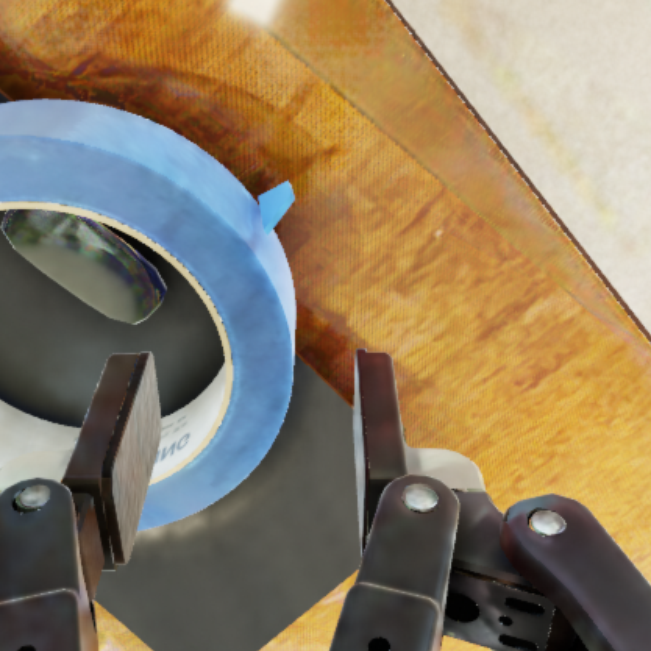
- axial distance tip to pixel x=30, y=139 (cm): 2.0
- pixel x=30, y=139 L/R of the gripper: left
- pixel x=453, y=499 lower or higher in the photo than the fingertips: lower
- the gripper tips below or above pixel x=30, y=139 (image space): below
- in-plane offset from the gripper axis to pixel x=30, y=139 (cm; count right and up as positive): -4.4, 4.5
